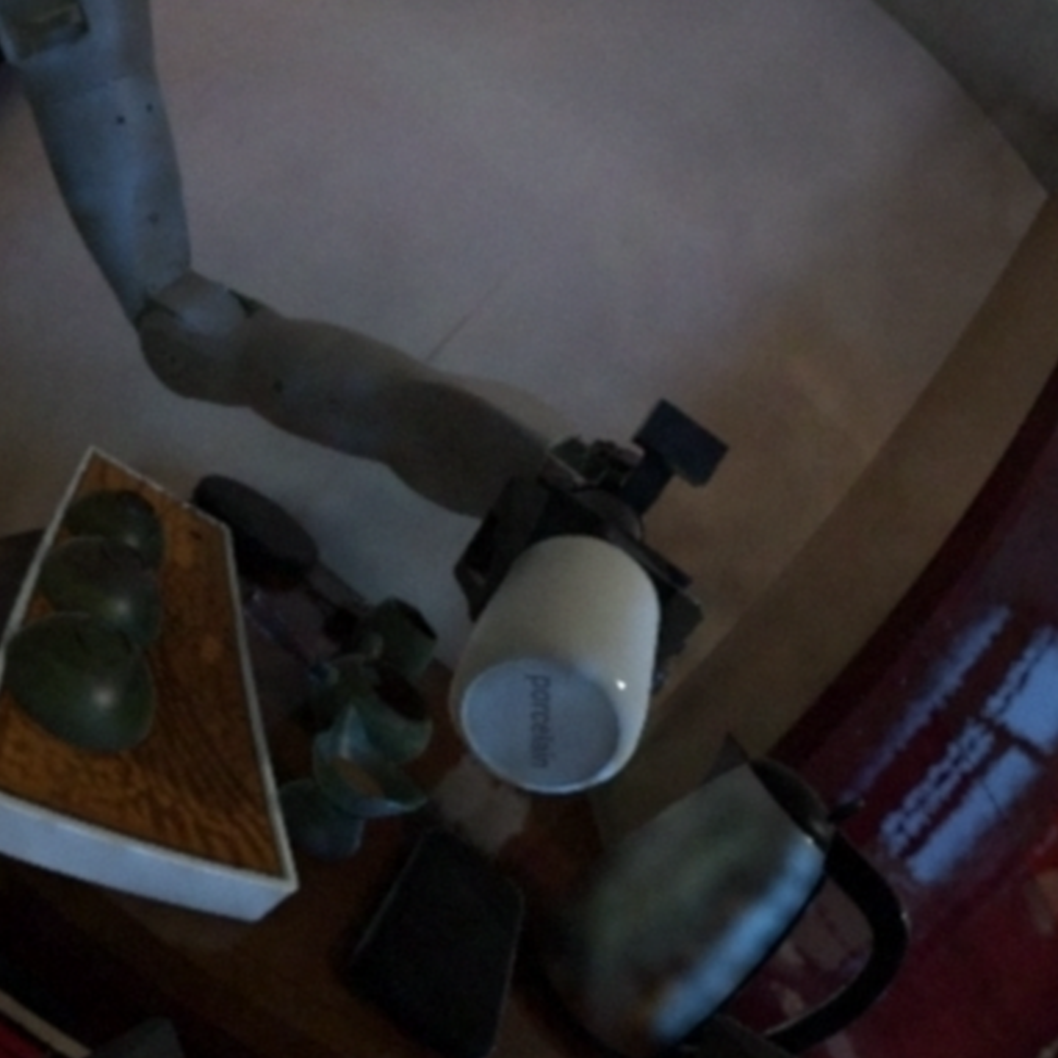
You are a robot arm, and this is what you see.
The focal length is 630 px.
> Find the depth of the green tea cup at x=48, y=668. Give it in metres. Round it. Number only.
0.22
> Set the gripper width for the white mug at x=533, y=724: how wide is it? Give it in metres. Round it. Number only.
0.07
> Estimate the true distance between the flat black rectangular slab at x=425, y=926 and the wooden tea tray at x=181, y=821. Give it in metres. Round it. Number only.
0.15
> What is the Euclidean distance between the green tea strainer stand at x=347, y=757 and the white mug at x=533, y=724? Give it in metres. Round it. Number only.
0.17
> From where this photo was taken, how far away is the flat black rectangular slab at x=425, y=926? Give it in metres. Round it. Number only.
0.32
